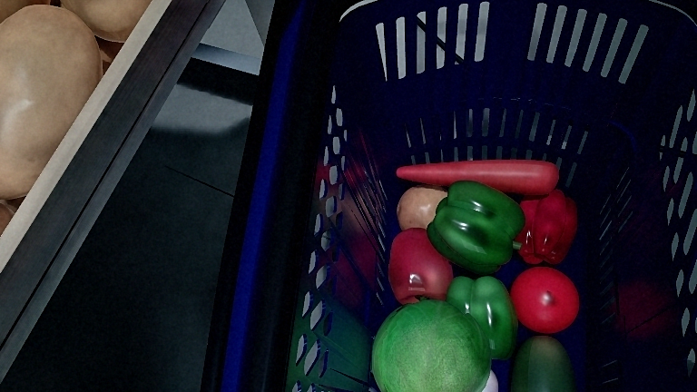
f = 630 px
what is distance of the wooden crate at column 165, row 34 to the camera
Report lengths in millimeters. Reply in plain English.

Seen from the camera, the wooden crate at column 165, row 34 lies at a depth of 289 millimeters.

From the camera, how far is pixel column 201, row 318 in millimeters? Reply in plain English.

In camera coordinates, pixel column 201, row 318 has a depth of 732 millimeters.

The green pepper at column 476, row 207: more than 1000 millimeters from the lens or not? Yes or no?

no

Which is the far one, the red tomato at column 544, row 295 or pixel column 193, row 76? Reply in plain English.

Between the red tomato at column 544, row 295 and pixel column 193, row 76, the more distant from the lens is pixel column 193, row 76.

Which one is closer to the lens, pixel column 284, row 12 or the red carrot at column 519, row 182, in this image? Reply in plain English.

Of the two, pixel column 284, row 12 and the red carrot at column 519, row 182, the one nearest the camera is pixel column 284, row 12.

